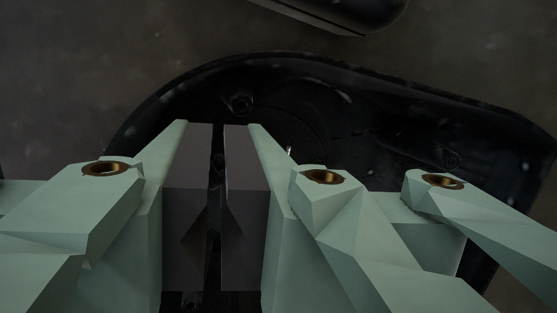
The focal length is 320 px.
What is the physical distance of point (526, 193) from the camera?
154 mm

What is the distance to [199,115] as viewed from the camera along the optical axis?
0.567ft

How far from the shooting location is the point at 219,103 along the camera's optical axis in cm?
17.3

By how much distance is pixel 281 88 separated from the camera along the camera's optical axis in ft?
0.579

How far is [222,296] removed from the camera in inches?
7.35

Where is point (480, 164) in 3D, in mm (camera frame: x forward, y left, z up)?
(172, -103, -4)

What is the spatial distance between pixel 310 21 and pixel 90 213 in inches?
5.67

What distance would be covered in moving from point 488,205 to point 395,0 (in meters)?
0.099

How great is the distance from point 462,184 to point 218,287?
17.0 centimetres

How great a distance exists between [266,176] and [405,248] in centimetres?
3.1

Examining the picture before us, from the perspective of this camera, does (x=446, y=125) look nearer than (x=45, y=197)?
No

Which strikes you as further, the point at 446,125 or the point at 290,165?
the point at 446,125

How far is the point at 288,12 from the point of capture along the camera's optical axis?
0.143 meters

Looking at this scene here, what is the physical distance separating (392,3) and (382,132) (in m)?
0.081

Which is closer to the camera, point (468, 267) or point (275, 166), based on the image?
point (275, 166)

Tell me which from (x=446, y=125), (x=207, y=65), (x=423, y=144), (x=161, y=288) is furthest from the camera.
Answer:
(x=446, y=125)

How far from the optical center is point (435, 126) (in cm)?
18.1

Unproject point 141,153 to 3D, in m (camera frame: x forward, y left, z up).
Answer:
(0.064, 0.028, 0.001)

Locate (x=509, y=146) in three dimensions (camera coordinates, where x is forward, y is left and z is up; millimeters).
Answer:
(164, -112, 5)

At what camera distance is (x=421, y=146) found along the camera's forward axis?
15.8cm

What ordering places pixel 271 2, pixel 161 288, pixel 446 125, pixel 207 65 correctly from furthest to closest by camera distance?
pixel 446 125 → pixel 271 2 → pixel 207 65 → pixel 161 288

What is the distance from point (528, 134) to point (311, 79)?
0.330 feet

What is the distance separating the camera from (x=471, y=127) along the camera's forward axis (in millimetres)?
170
